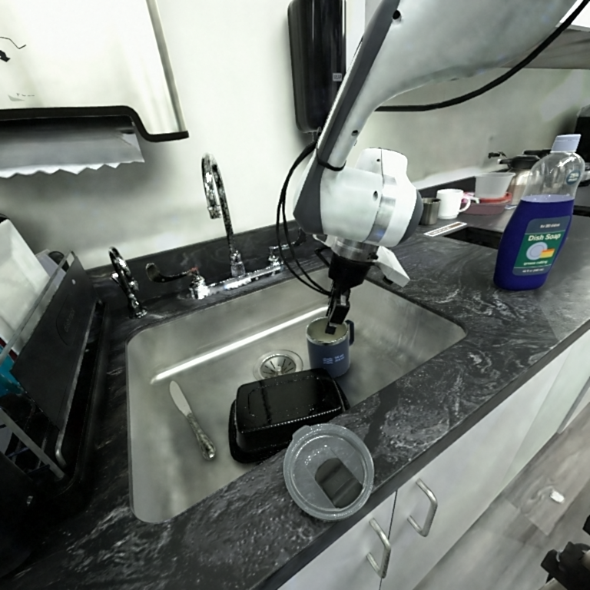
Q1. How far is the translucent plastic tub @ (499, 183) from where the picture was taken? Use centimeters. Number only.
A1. 95.2

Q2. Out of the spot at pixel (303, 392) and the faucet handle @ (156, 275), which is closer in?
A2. spot at pixel (303, 392)

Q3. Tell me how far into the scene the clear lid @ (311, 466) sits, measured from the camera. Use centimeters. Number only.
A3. 28.1

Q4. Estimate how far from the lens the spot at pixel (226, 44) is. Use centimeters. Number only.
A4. 56.0

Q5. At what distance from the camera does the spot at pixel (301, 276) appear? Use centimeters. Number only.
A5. 72.6

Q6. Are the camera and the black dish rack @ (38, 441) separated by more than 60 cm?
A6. Nope

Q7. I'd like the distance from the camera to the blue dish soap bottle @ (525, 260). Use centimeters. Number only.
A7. 50.7

